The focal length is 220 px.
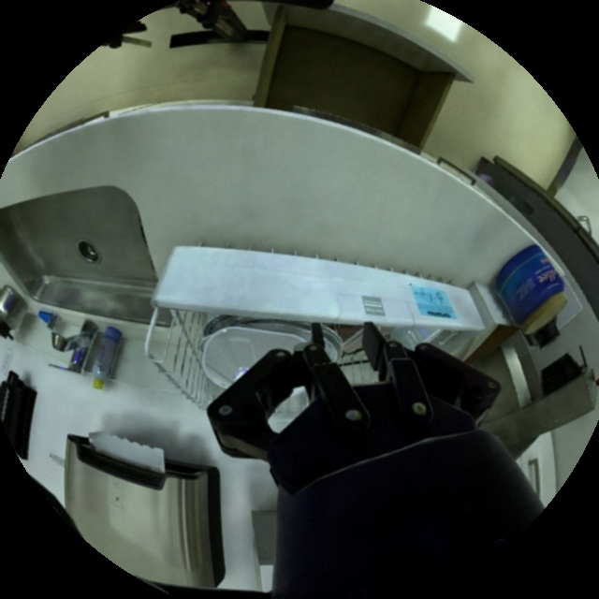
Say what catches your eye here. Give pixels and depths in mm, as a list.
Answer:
- bottle (100,364): 440 mm
- dish rack (307,293): 273 mm
- blue coffee canister (522,276): 311 mm
- faucet (80,357): 421 mm

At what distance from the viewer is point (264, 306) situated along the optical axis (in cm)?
24.8

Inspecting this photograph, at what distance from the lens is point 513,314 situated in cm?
35.4

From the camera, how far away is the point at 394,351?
0.373ft

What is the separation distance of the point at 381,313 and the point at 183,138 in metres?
0.33

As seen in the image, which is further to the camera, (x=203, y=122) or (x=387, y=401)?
(x=203, y=122)

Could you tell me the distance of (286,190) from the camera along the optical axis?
261mm

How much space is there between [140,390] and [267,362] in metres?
0.65

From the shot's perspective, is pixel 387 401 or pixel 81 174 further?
pixel 81 174

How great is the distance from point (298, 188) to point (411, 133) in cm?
42.2

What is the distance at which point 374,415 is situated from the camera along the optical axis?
0.242 feet

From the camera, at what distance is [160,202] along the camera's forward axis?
0.25 meters

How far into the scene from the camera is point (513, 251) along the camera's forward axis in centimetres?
33.2

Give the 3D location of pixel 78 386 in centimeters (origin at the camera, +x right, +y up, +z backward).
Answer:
(-72.4, -28.3, -42.6)

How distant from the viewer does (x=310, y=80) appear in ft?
1.18

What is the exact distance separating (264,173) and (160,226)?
0.18m

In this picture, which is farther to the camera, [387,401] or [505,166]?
[505,166]

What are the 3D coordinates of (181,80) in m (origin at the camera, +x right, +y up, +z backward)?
(-0.524, 0.971, -0.532)
